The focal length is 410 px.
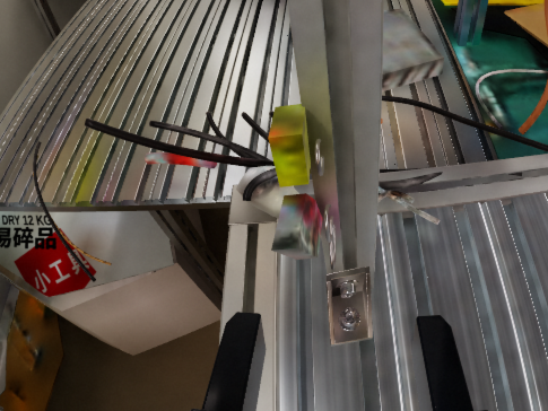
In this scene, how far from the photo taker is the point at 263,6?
60.9 centimetres

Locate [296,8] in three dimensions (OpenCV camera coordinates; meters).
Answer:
(0.006, -0.059, 0.115)

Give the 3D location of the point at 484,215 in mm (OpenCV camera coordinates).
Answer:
(158, 12, 286)

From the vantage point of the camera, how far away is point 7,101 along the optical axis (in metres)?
1.24

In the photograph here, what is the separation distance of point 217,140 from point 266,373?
0.23 m

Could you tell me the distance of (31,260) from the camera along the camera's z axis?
882 millimetres

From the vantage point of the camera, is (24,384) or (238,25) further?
(24,384)

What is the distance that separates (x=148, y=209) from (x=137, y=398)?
0.78 meters

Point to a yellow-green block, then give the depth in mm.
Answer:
[293, 172], 155 mm

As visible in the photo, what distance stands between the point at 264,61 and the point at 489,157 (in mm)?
315

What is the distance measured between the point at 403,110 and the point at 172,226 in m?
0.49

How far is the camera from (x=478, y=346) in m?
0.23

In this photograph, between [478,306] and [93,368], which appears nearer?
[478,306]

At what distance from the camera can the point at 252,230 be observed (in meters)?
0.34

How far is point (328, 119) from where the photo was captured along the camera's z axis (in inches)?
5.97

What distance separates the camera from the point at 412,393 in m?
0.23

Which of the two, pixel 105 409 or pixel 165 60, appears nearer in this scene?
pixel 165 60

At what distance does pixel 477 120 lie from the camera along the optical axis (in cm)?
40.1
